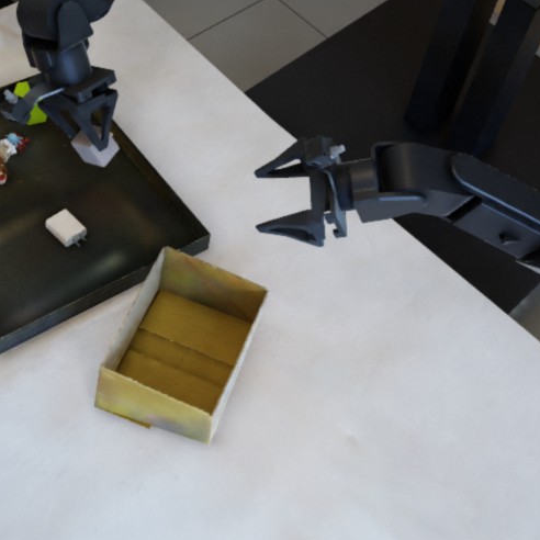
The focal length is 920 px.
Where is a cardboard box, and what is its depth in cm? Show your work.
Pixel: (169, 321)
Edges: (145, 427), (212, 264)
Span in the image = sqrt((212 - 145)**2 + (427 - 264)**2) = 176 px
Physical span ~ 21.4 cm
Distance from the camera = focal length * physical span / span in the image = 920 * 21.4 / 176 = 111.9 cm
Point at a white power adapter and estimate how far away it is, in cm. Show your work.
Pixel: (71, 234)
Edges: (53, 215), (78, 240)
Span in the image = sqrt((78 - 53)**2 + (240 - 215)**2) = 35 px
Physical span ~ 4.9 cm
Distance from the camera = focal length * physical span / span in the image = 920 * 4.9 / 35 = 128.8 cm
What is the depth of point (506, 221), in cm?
106.3
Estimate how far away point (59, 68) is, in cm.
111.8
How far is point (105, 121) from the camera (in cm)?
118.0
